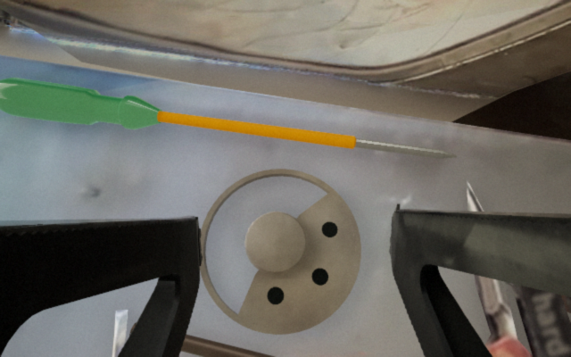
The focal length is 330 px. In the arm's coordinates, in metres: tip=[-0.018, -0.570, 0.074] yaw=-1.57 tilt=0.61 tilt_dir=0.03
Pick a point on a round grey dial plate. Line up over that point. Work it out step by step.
Round grey dial plate: pixel (321, 240)
Going straight down, the gripper lands at: (294, 264)
Error right in the image: about 0.015 m
Error up in the image: about 0.013 m
Image right, in the arm's axes = (cos(yaw), sin(yaw)) = (cos(-1.57), sin(-1.57)) = (0.001, -1.000)
Image up, in the arm's axes = (-sin(yaw), cos(yaw)) = (1.000, 0.001)
Move = error right * image right + error up * image up = 0.015 * (0.001, -1.000) + 0.013 * (1.000, 0.001) = (0.013, -0.015) m
New position = tip + move = (-0.018, -0.570) + (0.013, -0.015) = (-0.005, -0.585) m
Distance to move = sqrt(0.013^2 + (-0.015)^2) = 0.01985 m
Lined up to begin with (within 0.02 m)? 0.01985 < 0.02, so yes
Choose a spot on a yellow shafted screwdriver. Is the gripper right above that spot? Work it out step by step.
Yellow shafted screwdriver: pixel (144, 115)
Going straight down, the gripper lands at: (294, 264)
Error right in the image: about -0.087 m
Error up in the image: about 0.084 m
Image right, in the arm's axes = (cos(yaw), sin(yaw)) = (cos(-1.57), sin(-1.57)) = (0.001, -1.000)
Image up, in the arm's axes = (-sin(yaw), cos(yaw)) = (1.000, 0.001)
Move = error right * image right + error up * image up = -0.087 * (0.001, -1.000) + 0.084 * (1.000, 0.001) = (0.084, 0.087) m
New position = tip + move = (-0.018, -0.570) + (0.084, 0.087) = (0.066, -0.483) m
Distance to move = sqrt(0.084^2 + 0.087^2) = 0.121 m
Lined up (within 0.02 m)? 0.121 >= 0.02, so no
